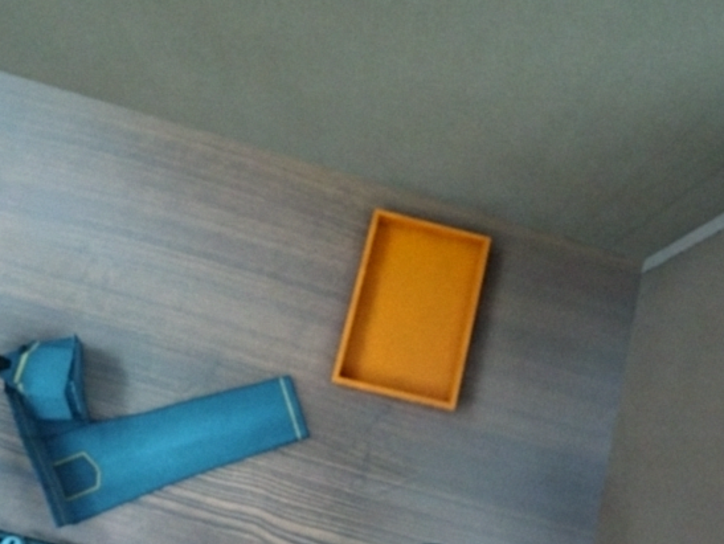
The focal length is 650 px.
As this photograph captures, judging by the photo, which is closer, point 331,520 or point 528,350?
point 331,520

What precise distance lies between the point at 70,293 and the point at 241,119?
0.41 m

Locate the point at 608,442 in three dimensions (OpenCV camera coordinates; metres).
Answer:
(0.432, 0.299, 1.088)

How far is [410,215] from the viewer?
1183 millimetres

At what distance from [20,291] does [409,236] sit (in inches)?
26.02

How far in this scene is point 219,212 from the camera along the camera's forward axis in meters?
1.18

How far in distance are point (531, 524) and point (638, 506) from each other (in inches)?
7.82

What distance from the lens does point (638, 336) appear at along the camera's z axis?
1100 mm

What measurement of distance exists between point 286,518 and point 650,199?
0.76 meters

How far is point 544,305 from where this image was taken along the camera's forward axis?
1147mm

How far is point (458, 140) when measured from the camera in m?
0.96

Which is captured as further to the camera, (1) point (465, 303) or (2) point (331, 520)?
(1) point (465, 303)

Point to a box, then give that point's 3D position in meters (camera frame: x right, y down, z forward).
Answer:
[405, 323], at (0.078, 0.091, 1.129)

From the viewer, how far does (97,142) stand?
47.41 inches

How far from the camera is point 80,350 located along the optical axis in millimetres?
1097

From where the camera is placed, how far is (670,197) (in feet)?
3.02

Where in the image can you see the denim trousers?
(219, 430)

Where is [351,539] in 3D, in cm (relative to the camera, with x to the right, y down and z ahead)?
(-1.7, 43.9, 104.4)
